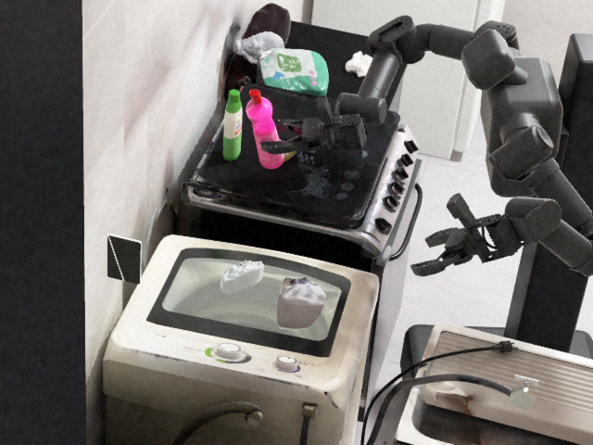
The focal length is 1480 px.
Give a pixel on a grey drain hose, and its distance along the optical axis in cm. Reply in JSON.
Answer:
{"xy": [243, 406], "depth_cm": 341.6}

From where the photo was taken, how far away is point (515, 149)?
140.72 inches

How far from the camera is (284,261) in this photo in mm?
3915

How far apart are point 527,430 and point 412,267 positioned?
486 millimetres

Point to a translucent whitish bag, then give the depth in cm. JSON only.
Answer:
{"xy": [297, 294], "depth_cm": 359.6}

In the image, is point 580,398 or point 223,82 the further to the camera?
point 223,82

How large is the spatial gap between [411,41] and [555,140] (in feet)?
1.886

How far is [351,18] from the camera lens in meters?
5.505

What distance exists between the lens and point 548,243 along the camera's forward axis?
3451 millimetres

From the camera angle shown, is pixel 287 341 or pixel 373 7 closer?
pixel 287 341

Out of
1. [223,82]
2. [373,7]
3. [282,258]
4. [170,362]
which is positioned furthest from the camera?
[373,7]

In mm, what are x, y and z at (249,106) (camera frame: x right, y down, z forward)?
(-124, -307, 3913)

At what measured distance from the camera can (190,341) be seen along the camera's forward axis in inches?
139.80

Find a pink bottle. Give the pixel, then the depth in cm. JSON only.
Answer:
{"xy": [263, 107], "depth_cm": 390.5}

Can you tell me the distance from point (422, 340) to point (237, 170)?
85.3 centimetres

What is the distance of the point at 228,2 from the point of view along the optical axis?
4391 millimetres

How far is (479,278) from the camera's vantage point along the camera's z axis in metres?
5.208

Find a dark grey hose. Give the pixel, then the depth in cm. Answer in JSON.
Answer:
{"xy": [461, 379], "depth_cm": 335.9}

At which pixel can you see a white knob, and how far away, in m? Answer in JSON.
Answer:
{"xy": [232, 353], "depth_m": 3.474}

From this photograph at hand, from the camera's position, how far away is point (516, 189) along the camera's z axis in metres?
3.596

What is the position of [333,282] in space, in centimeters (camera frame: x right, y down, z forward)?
(9.5, 15.5, 384.0)

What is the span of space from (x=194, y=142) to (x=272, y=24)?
587 millimetres
